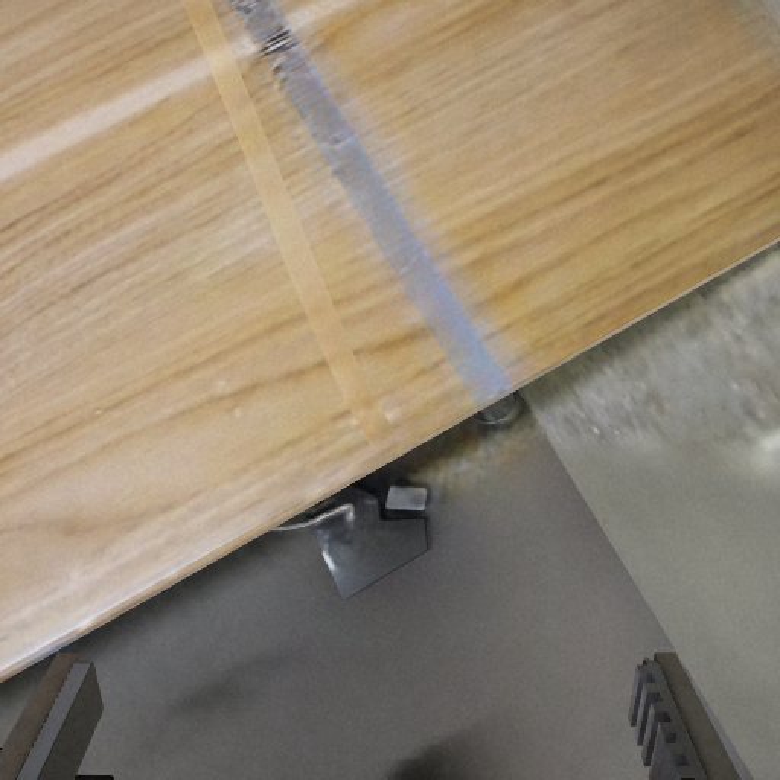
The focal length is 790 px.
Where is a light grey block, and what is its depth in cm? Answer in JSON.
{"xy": [409, 498], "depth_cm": 120.6}
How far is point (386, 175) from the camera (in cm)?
39.1
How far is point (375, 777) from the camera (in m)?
1.160
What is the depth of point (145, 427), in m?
0.370
